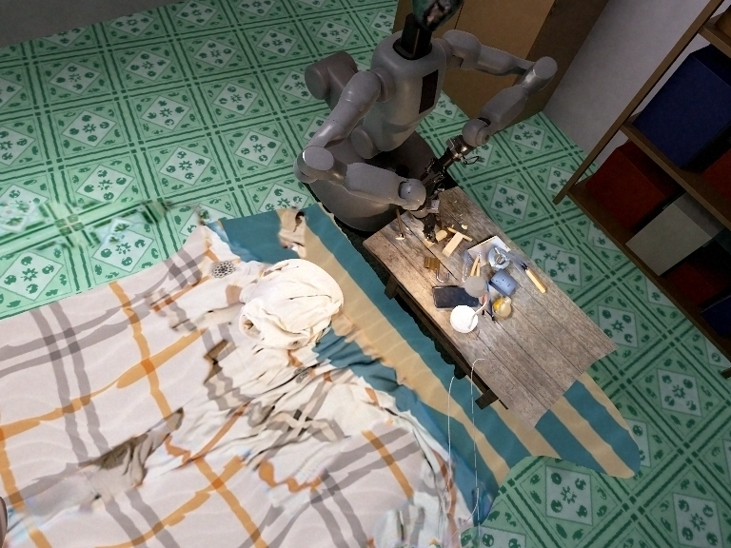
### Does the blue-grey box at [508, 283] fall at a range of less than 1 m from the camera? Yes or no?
No.

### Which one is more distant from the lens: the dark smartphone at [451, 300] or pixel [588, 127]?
pixel [588, 127]

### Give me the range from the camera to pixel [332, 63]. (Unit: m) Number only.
2.1

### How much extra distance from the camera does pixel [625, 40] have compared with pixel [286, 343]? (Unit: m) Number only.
0.4

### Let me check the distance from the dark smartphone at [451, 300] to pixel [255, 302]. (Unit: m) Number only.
0.8

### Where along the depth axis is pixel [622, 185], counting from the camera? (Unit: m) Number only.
2.3

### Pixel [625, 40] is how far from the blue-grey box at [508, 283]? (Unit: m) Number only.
1.4

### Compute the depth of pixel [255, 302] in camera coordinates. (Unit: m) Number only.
2.0

